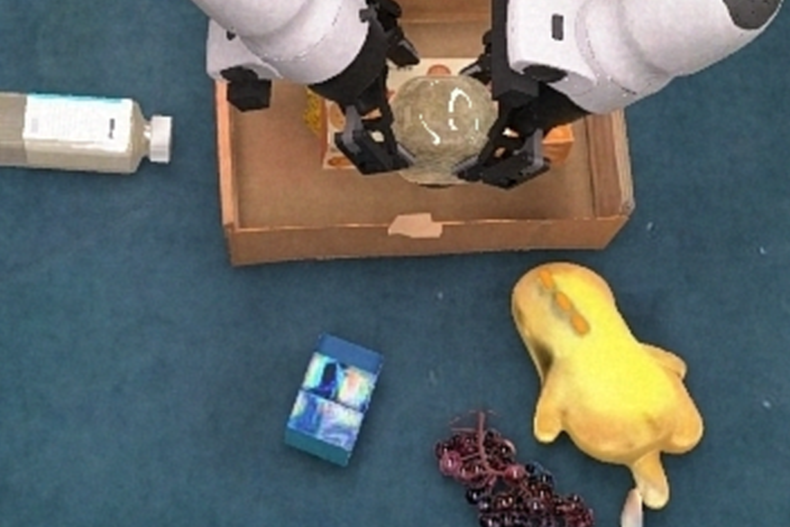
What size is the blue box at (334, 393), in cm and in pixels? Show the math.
Physical size ≈ 10.7 cm
Edge pixels: (313, 454), (353, 343)
Apparent size = √((353 − 313)² + (454 − 343)²) = 118 px
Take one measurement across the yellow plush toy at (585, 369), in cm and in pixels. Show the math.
Physical size ≈ 20.8 cm
Edge pixels: (517, 282), (661, 465)
Apparent size = √((661 − 517)² + (465 − 282)²) = 233 px
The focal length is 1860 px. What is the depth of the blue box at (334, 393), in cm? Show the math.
Depth = focal length × physical size ÷ apparent size = 1860 × 10.7 ÷ 118 = 168.7 cm
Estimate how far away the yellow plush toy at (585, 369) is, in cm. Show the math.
Depth = focal length × physical size ÷ apparent size = 1860 × 20.8 ÷ 233 = 166.0 cm
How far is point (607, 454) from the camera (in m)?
1.637
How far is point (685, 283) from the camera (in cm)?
176.1
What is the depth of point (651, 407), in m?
1.627
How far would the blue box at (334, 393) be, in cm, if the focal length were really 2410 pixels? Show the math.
Depth = focal length × physical size ÷ apparent size = 2410 × 10.7 ÷ 118 = 218.5 cm
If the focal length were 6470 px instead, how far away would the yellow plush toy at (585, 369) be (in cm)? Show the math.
Depth = focal length × physical size ÷ apparent size = 6470 × 20.8 ÷ 233 = 577.6 cm
